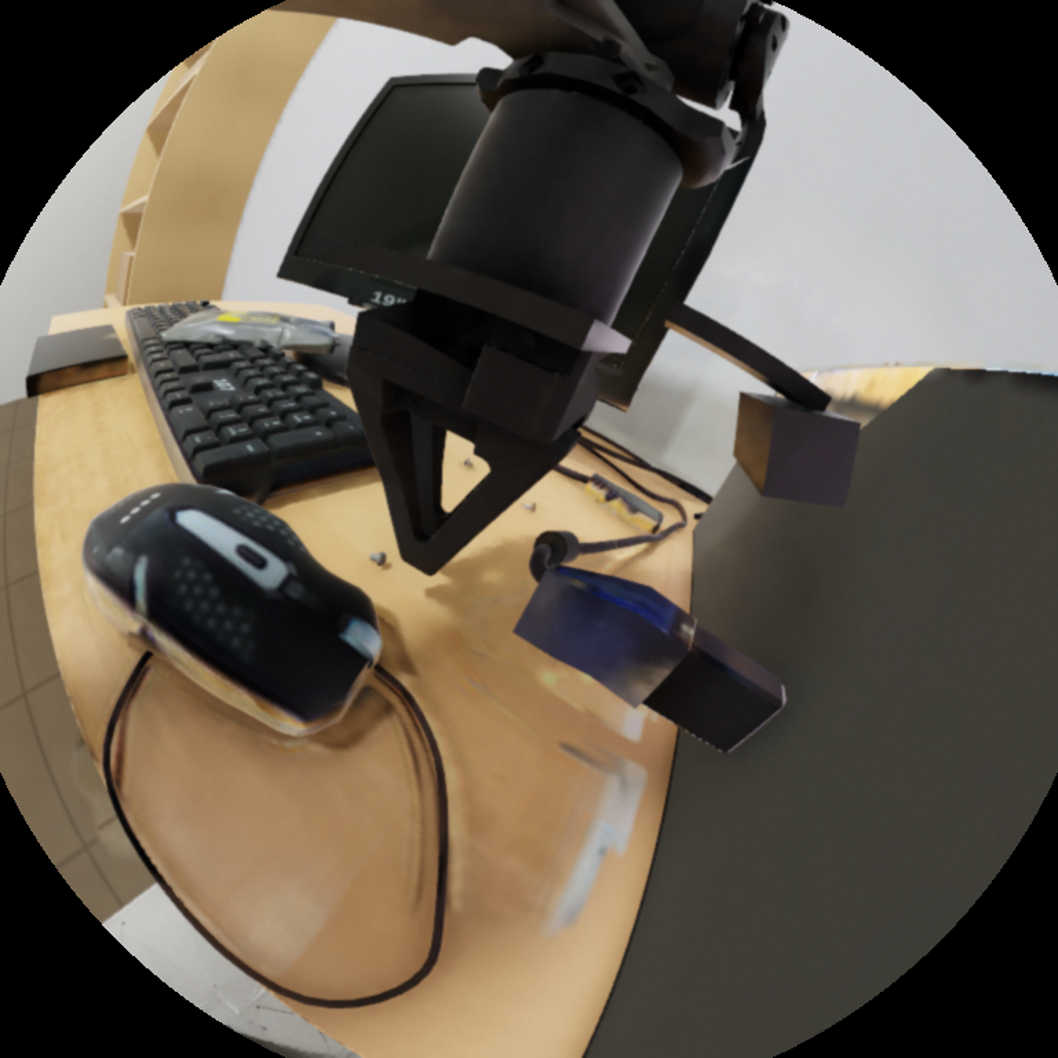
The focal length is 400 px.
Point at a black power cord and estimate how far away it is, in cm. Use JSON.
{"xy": [597, 485], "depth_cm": 30.5}
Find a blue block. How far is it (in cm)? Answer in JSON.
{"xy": [587, 612], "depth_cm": 10.1}
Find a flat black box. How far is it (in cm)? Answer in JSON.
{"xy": [109, 361], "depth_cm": 16.3}
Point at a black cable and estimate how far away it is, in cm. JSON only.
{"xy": [565, 543], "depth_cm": 15.2}
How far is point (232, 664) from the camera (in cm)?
7.6
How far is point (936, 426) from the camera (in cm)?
6.8
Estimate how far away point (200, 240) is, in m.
0.726
